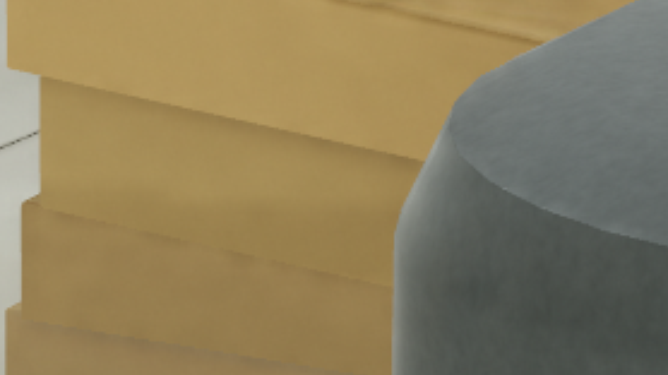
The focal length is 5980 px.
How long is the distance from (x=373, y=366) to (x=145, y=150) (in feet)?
0.399

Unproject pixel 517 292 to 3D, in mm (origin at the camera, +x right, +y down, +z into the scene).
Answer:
(55, 31, 1804)

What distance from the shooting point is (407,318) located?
1.865m

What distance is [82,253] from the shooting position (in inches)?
90.14

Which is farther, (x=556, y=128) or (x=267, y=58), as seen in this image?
(x=267, y=58)

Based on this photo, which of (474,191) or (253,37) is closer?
(474,191)

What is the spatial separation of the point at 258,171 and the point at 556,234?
447 mm

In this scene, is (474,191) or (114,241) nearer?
(474,191)

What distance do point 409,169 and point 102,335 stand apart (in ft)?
0.560

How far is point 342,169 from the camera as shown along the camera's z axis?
87.14 inches

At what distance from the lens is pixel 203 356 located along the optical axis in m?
2.281

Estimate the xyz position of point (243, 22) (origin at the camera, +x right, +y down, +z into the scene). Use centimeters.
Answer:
(-3.3, -6.1, 221.3)

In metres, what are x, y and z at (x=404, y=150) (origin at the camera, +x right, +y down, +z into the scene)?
(0.026, -0.014, 2.185)

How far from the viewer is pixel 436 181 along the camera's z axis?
6.137ft

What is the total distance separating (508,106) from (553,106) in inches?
0.87

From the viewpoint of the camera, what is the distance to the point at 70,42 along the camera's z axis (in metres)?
2.261

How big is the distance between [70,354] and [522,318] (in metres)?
0.539

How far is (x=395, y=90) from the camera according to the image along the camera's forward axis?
7.157 ft

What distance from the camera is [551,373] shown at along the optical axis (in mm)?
1792

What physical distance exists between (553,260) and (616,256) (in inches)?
0.95

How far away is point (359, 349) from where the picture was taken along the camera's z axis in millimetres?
2232
